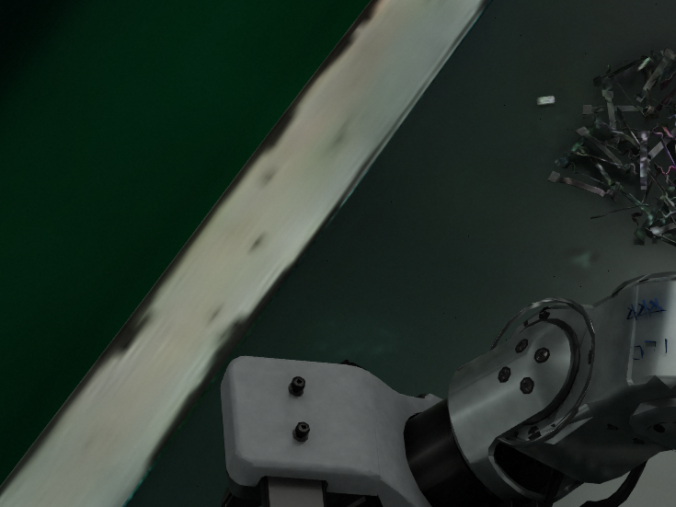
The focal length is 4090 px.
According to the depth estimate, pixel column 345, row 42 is 1.8 m from the camera.
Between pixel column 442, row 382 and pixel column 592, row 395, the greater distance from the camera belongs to pixel column 442, row 382.
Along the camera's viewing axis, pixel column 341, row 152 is 1.8 m out.
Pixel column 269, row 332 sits 1.8 m from the camera.
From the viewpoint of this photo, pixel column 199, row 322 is 1.8 m away.
